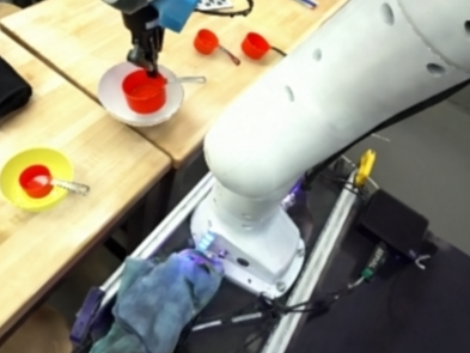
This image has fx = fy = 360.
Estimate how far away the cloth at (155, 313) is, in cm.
56.6
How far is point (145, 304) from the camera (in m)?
0.539
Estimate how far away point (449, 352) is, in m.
0.645
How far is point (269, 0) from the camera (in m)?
1.162
